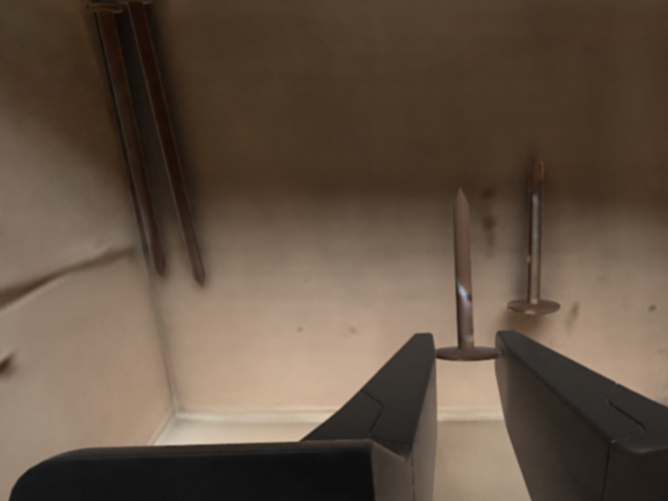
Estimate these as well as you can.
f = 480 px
Prompt: how far r the fingers from the brown rusty nail located at (533, 267)
Give it in cm. Leave out the unit.
Response: 4.2

Prompt: After going 7.6 centimetres forward, am I still short of the rusty nails located at (170, 156)?
Response: no

Prompt: Would you say the end effector should go up or down, in its camera view, to point directly at the rusty nails located at (170, 156)?
Response: up

